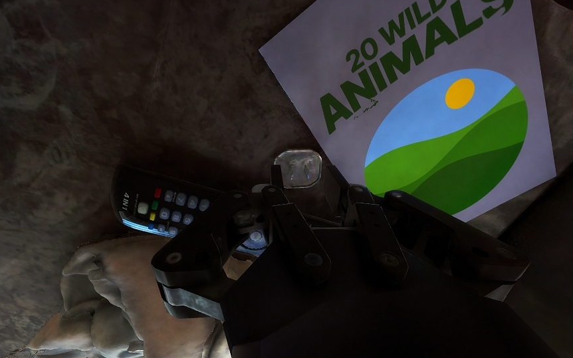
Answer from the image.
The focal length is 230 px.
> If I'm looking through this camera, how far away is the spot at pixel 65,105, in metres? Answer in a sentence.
That's 0.155 m.
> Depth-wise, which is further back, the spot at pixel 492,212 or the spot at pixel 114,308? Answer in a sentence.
I'd go with the spot at pixel 492,212.
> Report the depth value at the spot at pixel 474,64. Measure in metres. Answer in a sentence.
Its depth is about 0.171 m.
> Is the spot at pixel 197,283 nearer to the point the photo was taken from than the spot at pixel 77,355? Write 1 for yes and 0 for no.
1
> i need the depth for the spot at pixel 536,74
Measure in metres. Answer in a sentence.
I'd estimate 0.179 m.
